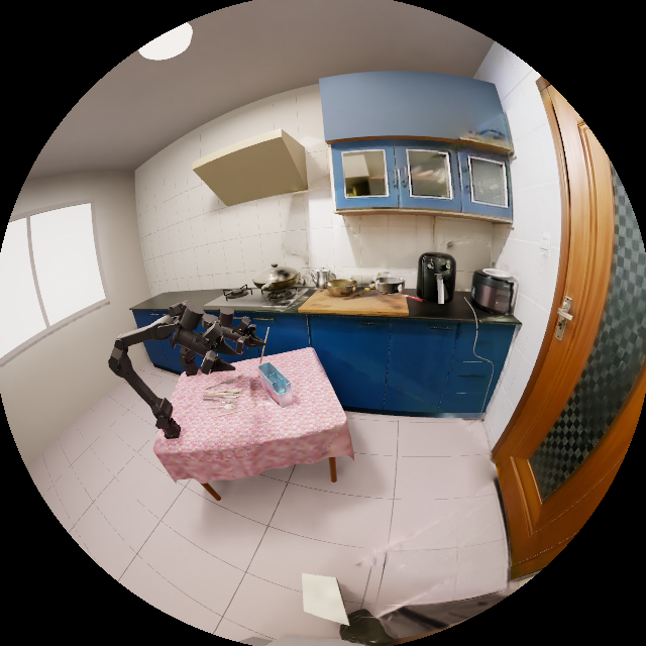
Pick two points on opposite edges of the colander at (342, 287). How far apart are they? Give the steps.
True span ≈ 19.3 cm
Endpoints: (326, 287), (357, 287)
Apparent span = 357 − 326 = 31 px
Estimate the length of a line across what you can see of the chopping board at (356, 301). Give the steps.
True span ≈ 60.8 cm
Endpoints: (306, 299), (406, 303)
Apparent span = √((406 − 306)² + (303 − 299)²) = 100 px
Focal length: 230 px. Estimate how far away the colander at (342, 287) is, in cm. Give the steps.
Depth = focal length × true span ÷ apparent span = 230 × 19.3 ÷ 31 = 143.2 cm
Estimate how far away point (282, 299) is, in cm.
151.6
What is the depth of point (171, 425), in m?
0.68
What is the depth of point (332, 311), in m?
1.24
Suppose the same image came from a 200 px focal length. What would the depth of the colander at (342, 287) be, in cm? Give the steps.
Depth = focal length × true span ÷ apparent span = 200 × 19.3 ÷ 31 = 124.5 cm
